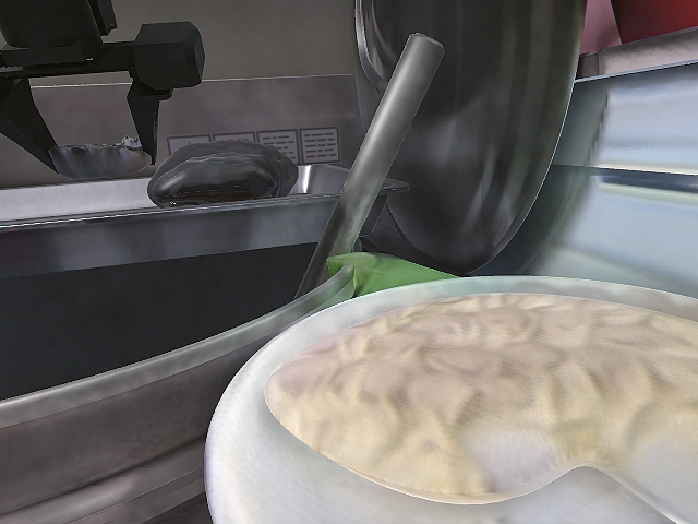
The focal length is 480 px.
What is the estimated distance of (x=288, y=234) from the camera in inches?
15.42

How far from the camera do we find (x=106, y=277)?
0.647 meters

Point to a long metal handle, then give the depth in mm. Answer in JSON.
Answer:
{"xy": [411, 87], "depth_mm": 310}

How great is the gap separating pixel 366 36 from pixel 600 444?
483mm

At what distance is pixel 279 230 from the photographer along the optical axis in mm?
388

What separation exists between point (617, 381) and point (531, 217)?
0.222 metres

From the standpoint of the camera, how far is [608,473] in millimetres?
181

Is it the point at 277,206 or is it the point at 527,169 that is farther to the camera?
the point at 277,206

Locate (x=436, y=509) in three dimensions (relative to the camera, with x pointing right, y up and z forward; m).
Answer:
(0.032, -0.091, 0.177)

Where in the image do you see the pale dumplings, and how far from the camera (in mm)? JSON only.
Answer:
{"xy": [419, 424], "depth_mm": 167}

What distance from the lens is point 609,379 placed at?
183mm

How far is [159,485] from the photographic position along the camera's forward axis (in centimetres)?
19.8

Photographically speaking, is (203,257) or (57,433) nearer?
(57,433)

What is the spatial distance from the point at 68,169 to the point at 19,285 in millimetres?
311

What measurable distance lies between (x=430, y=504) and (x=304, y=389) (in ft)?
0.209

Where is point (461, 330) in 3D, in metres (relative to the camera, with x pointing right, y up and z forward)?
(0.054, -0.033, 0.230)

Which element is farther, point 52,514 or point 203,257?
point 203,257

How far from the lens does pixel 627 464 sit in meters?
0.168

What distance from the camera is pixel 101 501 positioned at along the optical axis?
19.0 centimetres
